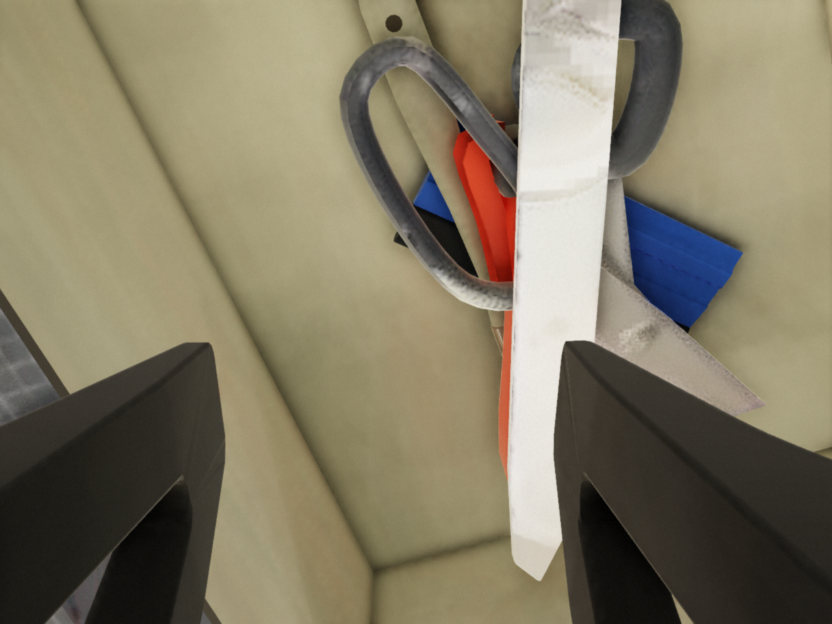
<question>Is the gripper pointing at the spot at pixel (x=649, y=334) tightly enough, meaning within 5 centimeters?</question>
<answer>No.</answer>
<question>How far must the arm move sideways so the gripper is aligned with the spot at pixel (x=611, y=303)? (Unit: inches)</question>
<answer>2 inches to the right.</answer>
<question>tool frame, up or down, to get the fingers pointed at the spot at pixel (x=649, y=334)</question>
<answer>Down.</answer>
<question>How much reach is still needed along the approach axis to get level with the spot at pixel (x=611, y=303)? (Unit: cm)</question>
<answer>Approx. 14 centimeters.</answer>
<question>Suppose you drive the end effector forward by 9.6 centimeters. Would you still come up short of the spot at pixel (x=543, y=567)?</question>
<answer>Yes.</answer>
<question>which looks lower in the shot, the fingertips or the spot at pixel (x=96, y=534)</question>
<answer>The spot at pixel (x=96, y=534).</answer>
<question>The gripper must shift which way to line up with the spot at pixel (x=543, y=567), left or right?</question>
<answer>Right.</answer>
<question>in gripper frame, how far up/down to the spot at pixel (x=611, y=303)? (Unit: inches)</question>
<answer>3 inches down.</answer>
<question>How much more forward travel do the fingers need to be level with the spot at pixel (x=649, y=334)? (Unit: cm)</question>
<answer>Approx. 14 centimeters.</answer>
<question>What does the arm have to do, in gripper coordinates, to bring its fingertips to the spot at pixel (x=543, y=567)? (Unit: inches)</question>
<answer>2 inches to the right, 6 inches down, 5 inches forward.</answer>
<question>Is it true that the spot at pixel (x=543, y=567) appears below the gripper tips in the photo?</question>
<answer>Yes.</answer>
